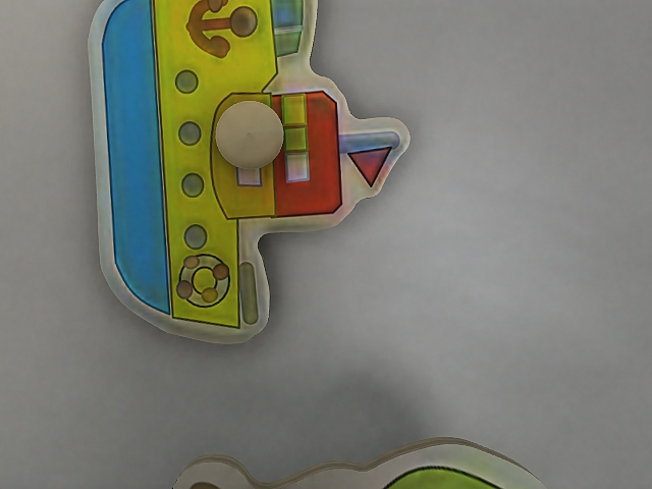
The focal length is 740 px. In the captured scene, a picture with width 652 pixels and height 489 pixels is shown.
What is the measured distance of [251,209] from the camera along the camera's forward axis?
0.489 ft

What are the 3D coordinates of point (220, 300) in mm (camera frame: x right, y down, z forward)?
(-21, 11, 149)

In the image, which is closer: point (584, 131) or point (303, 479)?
point (303, 479)

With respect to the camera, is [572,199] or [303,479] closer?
[303,479]

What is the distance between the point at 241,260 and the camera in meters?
0.15

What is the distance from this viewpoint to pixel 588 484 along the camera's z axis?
6.08 inches

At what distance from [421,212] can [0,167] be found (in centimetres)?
8.8

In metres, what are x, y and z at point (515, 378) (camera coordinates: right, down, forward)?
(0.039, 0.028, 0.154)

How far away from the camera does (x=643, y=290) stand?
0.504ft

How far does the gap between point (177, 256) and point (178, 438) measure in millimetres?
38

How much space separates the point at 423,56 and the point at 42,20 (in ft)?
0.26

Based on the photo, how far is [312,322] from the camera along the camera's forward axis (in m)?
0.15

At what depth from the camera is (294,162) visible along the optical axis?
14.9 centimetres

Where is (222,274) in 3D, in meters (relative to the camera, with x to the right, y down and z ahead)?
(-0.021, 0.006, 0.149)

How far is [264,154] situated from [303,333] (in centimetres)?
3.9

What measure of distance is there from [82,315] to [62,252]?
0.045 ft

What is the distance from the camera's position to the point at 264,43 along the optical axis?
0.487 ft

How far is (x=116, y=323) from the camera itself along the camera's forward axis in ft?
0.50

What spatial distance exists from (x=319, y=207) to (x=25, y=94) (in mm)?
66

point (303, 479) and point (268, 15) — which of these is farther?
point (268, 15)

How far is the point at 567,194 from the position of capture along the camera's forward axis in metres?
0.15
